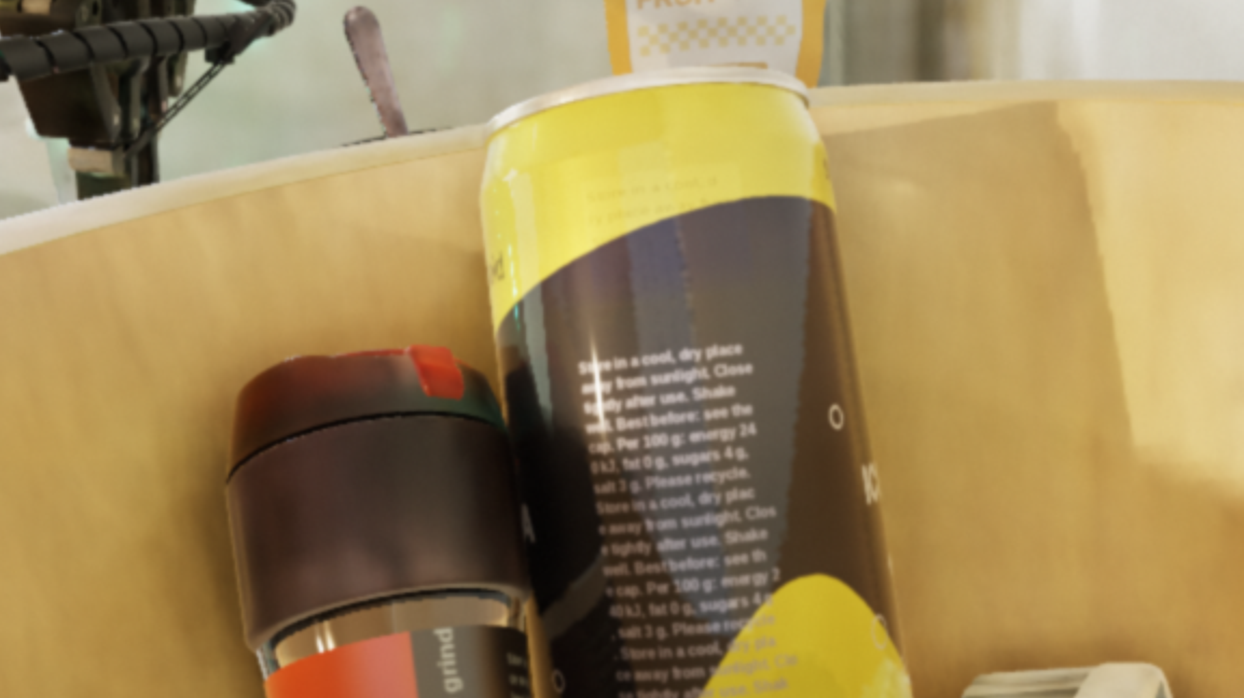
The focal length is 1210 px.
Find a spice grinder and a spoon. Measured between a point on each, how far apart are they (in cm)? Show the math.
Spice grinder: at (369, 505), depth ≈ 15.8 cm
Spoon: at (376, 54), depth ≈ 45.5 cm
Gap across the image ≈ 11.4 cm
Depth gap = 45.5 − 15.8 = 29.7 cm
Distance = √(gap across the image² + depth gap²) = √(11.4² + 29.7²) = 31.8 cm
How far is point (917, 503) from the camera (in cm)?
22.1
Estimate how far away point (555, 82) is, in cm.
97.8
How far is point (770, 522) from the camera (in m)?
0.16
